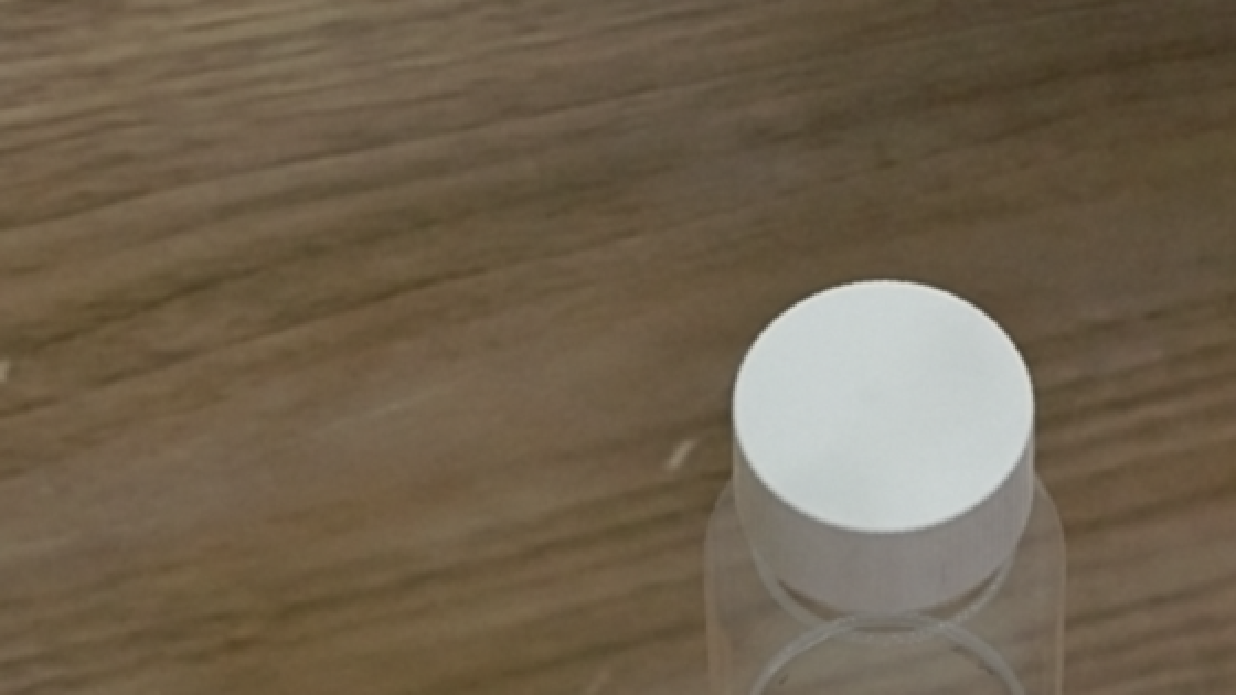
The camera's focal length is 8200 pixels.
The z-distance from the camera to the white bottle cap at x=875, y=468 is 39.4 in.
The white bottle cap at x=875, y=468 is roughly 1.4 in across.
